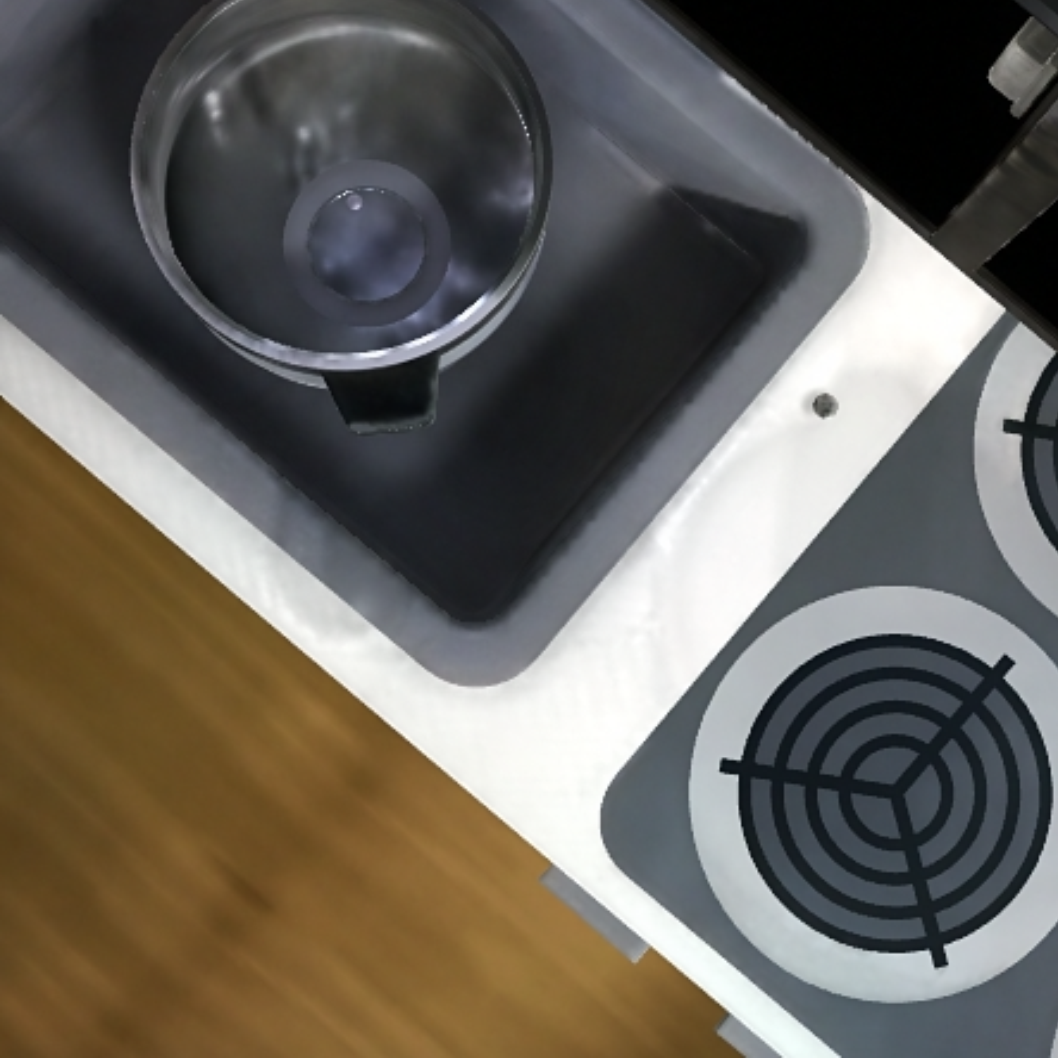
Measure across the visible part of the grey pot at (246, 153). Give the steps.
Actual size ≈ 12.6 cm
Edge pixels: (167, 45), (521, 295)
Apparent size = √((521 - 167)² + (295 - 45)²) = 433 px
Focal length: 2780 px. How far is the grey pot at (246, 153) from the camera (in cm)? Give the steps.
Depth = focal length × actual size / apparent size = 2780 × 12.6 / 433 = 80.9 cm
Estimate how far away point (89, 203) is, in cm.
85.7
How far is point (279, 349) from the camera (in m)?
0.80
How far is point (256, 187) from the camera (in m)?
0.86
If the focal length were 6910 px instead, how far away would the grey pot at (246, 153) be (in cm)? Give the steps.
Depth = focal length × actual size / apparent size = 6910 × 12.6 / 433 = 201.1 cm
